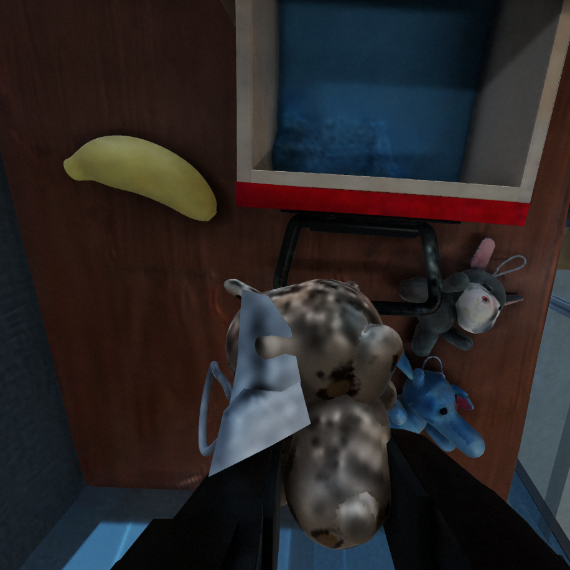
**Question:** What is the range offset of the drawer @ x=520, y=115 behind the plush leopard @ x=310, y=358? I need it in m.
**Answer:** 0.022

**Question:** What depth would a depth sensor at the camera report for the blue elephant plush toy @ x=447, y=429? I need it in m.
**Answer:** 0.180

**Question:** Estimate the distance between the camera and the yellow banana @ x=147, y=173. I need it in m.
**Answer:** 0.168

